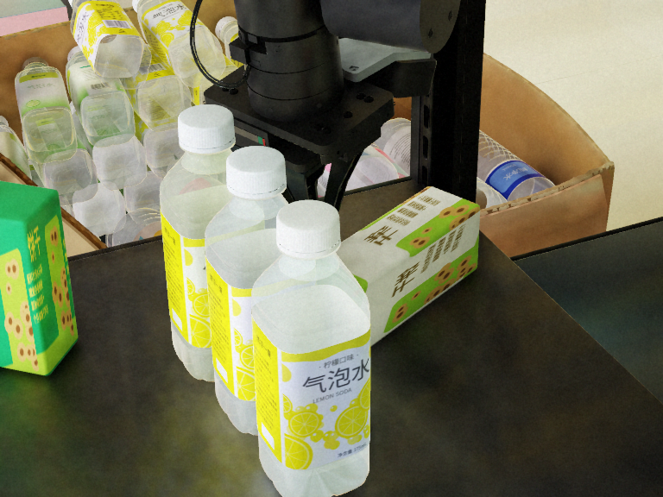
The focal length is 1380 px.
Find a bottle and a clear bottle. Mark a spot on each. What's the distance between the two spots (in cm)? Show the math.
Bottle: at (321, 374), depth ≈ 69.7 cm
Clear bottle: at (115, 46), depth ≈ 146.4 cm
Gap across the image ≈ 35.9 cm
Depth gap = 146.4 - 69.7 = 76.7 cm
Total distance = √(gap across the image² + depth gap²) = √(35.9² + 76.7²) = 84.7 cm
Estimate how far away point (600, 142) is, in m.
2.269
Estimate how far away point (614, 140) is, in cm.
227.6
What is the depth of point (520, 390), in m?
0.829
